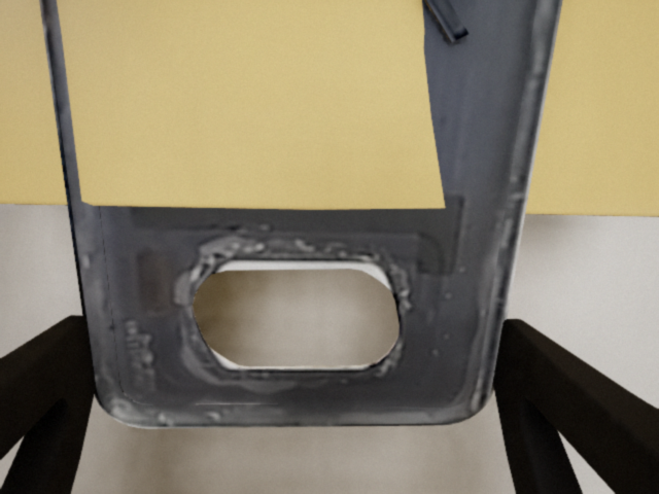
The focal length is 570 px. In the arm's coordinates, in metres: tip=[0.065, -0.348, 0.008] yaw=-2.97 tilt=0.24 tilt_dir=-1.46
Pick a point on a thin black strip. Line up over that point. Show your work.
Thin black strip: pixel (439, 8)
Going straight down, the gripper lands at: (296, 237)
Offset right in the picture ≈ 0.021 m
Offset up in the picture ≈ 0.060 m
Picture right, in the arm's axes = (cos(yaw), sin(yaw)) = (cos(-2.97), sin(-2.97)) = (-0.985, -0.171)
Picture up, in the arm's axes = (-sin(yaw), cos(yaw)) = (0.171, -0.985)
Move = offset right × picture right + offset up × picture up = 0.021 × (-0.985, -0.171) + 0.060 × (0.171, -0.985) = (-0.010, -0.063) m
Target = tip + move = (0.065, -0.348) + (-0.010, -0.063) = (0.055, -0.411) m
Length of the move = √((-0.010)² + (-0.063)²) = 0.064 m
Already lined up (within 0.02 m)? 0.064 ≥ 0.02, so no
